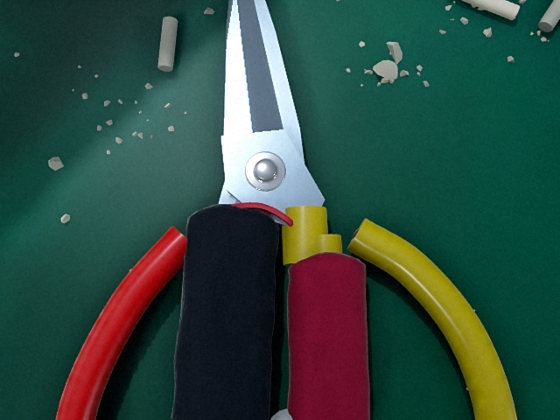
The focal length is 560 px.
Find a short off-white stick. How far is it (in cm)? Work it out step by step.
Position in the image: (171, 31)
Edges: (165, 71), (170, 16)
Size in the image = √((170 − 165)² + (71 − 16)²) = 55 px
Physical size ≈ 1.7 cm
Distance from the camera = focal length × physical size ÷ size in the image = 560 × 1.7 ÷ 55 = 17.3 cm
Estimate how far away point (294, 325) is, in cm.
14.3
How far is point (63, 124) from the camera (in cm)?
16.8
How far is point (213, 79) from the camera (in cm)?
17.1
